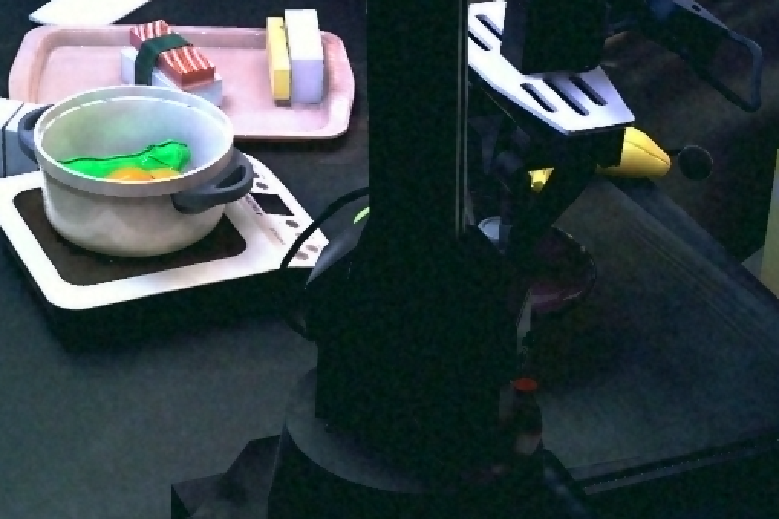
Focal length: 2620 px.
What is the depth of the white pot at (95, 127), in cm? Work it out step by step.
Physical size ≈ 11.8 cm
Edge pixels: (43, 202), (233, 133)
Size in the image = √((233 - 43)² + (202 - 133)²) = 202 px
Depth = focal length × physical size / size in the image = 2620 × 11.8 / 202 = 153.0 cm
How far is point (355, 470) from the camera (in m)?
1.213
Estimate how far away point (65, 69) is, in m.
1.776
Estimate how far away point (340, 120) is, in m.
1.708
